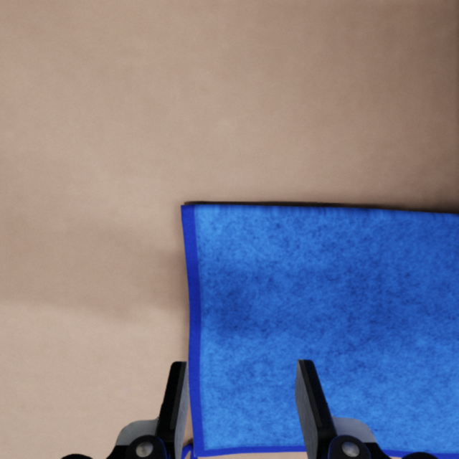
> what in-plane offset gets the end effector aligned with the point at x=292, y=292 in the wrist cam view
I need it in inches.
right 1.0 and up 0.9
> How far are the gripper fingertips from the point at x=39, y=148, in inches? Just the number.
5.3
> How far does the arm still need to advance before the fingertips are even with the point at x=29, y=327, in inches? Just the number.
1.5
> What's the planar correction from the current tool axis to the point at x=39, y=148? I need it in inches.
left 3.6 and up 3.6
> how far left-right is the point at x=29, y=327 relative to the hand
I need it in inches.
left 4.4
